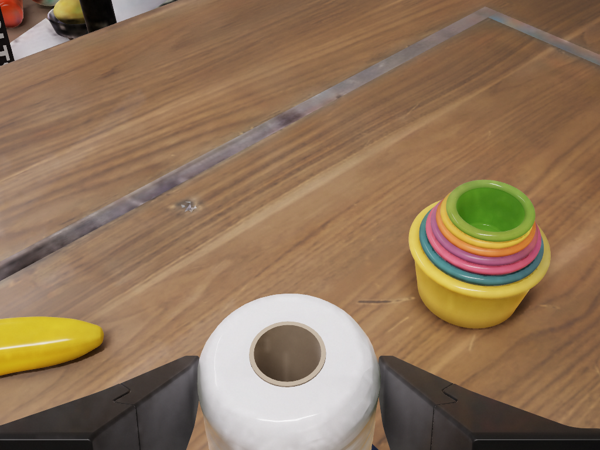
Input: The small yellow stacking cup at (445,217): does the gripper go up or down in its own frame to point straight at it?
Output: Down
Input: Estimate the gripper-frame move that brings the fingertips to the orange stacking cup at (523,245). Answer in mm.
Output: 131 mm right, 43 mm down, 201 mm forward
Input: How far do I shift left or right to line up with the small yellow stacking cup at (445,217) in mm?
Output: 88 mm right
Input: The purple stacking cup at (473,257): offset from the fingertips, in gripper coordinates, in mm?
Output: 102 mm right, 49 mm down, 198 mm forward
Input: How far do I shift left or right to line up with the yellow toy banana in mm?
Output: 145 mm left
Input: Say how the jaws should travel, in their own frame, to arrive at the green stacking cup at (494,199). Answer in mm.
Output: 122 mm right, 26 mm down, 237 mm forward
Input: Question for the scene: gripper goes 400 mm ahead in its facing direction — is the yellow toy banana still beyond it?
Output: No
